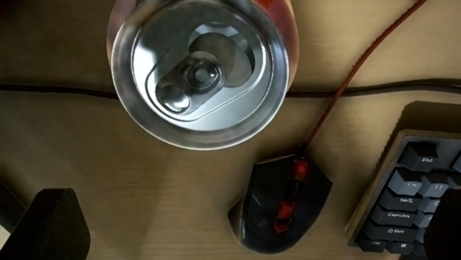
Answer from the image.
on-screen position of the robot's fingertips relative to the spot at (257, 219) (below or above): above
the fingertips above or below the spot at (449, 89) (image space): below
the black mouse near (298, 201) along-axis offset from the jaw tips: 4.5 inches
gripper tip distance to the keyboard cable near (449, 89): 7.9 inches
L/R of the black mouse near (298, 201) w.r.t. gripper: right
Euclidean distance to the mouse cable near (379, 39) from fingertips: 6.5 inches
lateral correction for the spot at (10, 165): left
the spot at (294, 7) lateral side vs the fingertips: right
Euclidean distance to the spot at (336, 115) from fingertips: 6.9 inches
